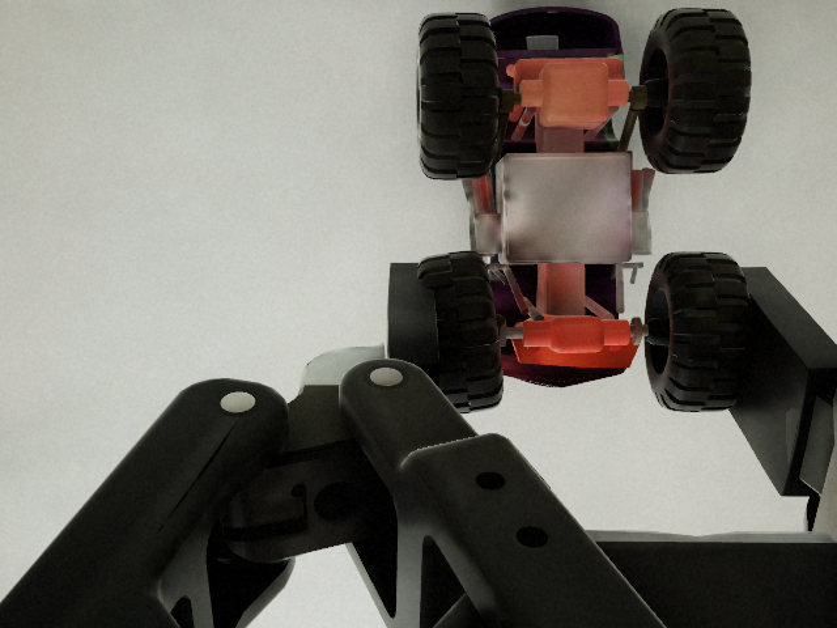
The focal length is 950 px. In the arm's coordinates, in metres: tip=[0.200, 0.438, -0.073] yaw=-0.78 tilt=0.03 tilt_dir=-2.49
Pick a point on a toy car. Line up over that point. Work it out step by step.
Toy car: pixel (512, 319)
Where the gripper would land: (559, 275)
Gap right in the picture ~ -0.009 m
Gap up in the picture ~ -0.010 m
Picture right, in the arm's axes = (cos(yaw), sin(yaw)) = (cos(-0.78), sin(-0.78)) = (0.711, -0.703)
Picture up, in the arm's axes = (-sin(yaw), cos(yaw)) = (0.703, 0.711)
Move = gap right * picture right + gap up * picture up = -0.009 * (0.711, -0.703) + (-0.010) * (0.703, 0.711) = (-0.013, -0.001) m
New position = tip + move = (0.200, 0.438) + (-0.013, -0.001) = (0.187, 0.437) m
Length of the move = sqrt((-0.013)**2 + (-0.001)**2) = 0.013 m
Lined up before moving (within 0.02 m)? 0.013 < 0.02, so yes
